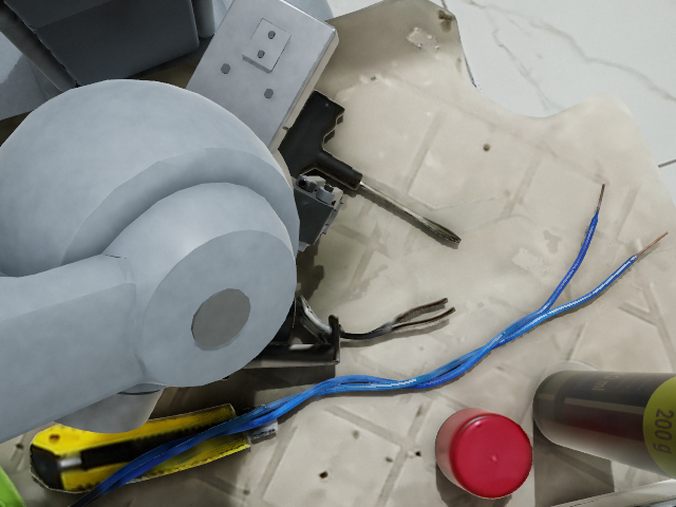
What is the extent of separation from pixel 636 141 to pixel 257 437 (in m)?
0.348

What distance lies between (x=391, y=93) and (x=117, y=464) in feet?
1.044

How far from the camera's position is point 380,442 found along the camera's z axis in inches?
21.44

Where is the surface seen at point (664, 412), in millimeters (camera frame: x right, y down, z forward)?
(151, 73, 367)

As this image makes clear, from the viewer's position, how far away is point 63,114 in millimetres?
223

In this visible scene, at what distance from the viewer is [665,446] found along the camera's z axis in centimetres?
36.4

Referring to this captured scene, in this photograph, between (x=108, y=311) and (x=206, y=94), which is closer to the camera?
(x=108, y=311)

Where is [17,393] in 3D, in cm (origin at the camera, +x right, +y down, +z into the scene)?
(-7.9, 3.4, 19.5)

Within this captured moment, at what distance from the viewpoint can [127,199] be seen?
8.15 inches

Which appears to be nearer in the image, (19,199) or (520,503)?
(19,199)

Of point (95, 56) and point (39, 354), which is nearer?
point (39, 354)

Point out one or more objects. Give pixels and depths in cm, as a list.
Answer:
- red cap [484,454]: 50.7 cm
- twisted blue wire [589,233]: 56.3 cm
- spray can [621,407]: 41.3 cm

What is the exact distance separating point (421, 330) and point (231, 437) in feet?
0.490

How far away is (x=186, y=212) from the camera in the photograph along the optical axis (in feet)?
0.690

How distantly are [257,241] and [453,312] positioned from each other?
0.342 m

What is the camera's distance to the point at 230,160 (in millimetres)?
223

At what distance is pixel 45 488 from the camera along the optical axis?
0.524 m

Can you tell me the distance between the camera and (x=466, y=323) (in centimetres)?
56.0
